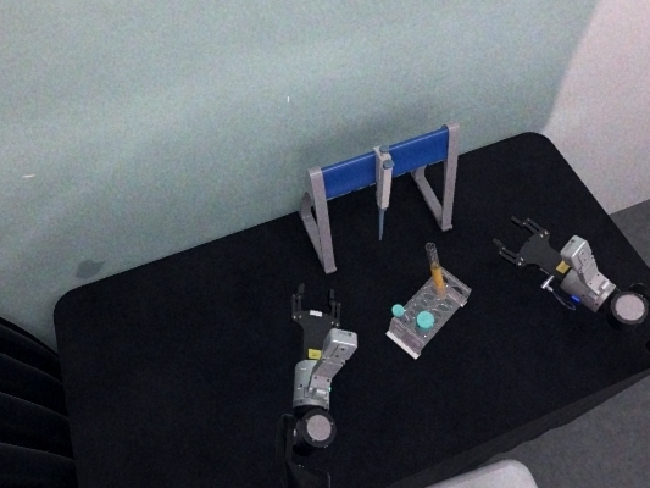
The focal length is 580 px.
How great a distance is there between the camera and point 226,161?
1.084 meters

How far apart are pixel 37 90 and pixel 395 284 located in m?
0.757

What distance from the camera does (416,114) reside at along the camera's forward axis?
119.2cm

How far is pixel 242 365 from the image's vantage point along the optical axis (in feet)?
3.783

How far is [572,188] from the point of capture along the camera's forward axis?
134.5 cm

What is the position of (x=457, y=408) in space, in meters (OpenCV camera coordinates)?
(0.254, 0.313, 1.109)

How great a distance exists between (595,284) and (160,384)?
0.829m

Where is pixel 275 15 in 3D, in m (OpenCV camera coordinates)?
(-0.073, -0.334, 0.848)

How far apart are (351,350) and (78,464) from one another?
588mm

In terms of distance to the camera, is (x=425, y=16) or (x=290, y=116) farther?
(x=290, y=116)

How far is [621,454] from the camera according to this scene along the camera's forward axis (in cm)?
182.4

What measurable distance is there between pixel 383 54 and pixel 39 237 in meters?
0.699

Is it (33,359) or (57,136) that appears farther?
(33,359)

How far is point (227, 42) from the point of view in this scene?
2.808 feet

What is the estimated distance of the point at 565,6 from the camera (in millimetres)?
1089

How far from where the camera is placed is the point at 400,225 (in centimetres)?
130.3

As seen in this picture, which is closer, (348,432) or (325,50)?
(325,50)
